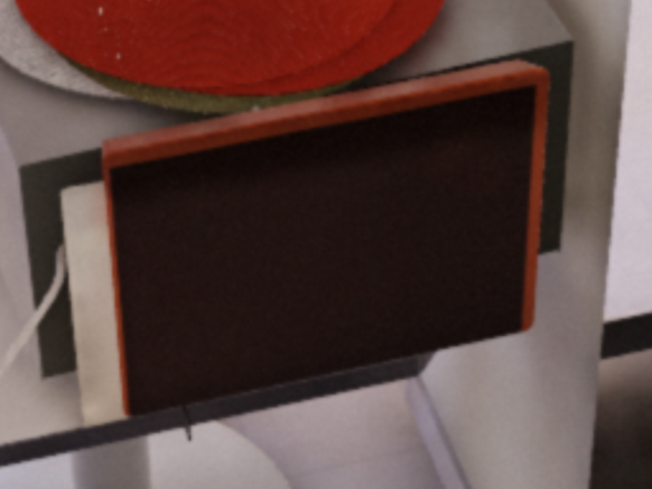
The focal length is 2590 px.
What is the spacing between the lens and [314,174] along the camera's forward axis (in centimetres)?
239.2

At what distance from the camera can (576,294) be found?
270.8 cm

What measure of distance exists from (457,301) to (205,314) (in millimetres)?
261

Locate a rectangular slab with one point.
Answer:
(416, 166)

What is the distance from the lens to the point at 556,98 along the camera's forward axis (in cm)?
252.3

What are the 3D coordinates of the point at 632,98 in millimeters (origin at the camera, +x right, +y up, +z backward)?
(477, 227, -4007)

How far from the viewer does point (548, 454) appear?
115.67 inches

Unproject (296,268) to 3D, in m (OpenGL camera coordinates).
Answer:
(-0.028, -0.023, -2.468)

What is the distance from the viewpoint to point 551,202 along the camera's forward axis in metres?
2.618

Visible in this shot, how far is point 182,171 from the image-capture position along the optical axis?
234.3 cm

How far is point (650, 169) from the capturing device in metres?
3.885

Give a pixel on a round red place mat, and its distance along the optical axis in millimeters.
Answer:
(271, 6), 2491 millimeters

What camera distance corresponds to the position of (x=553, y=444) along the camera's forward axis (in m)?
2.909
